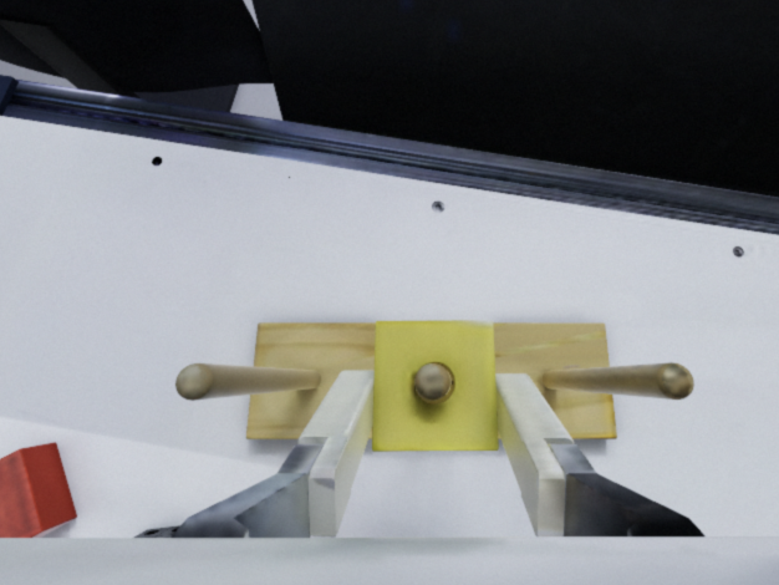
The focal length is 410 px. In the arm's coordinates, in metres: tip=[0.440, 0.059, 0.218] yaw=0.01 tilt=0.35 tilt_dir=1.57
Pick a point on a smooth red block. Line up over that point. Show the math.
Smooth red block: at (39, 502)
Spot straight below the gripper: (432, 382)
Error right in the picture ≈ -0.276 m
Error up in the picture ≈ -0.081 m
Picture right, in the arm's axes = (cos(yaw), sin(yaw)) = (cos(0.01), sin(0.01)) = (1.000, 0.010)
Picture up, in the arm's axes = (-sin(yaw), cos(yaw)) = (-0.010, 1.000)
Move = error right * picture right + error up * picture up = -0.276 * (1.000, 0.010) + (-0.081) * (-0.010, 1.000) = (-0.275, -0.084) m
Goal = tip + move = (0.440, 0.059) + (-0.275, -0.084) = (0.165, -0.025) m
Length of the move = sqrt((-0.275)^2 + (-0.084)^2) = 0.288 m
Lined up before moving (within 0.02 m)? 0.288 >= 0.02, so no
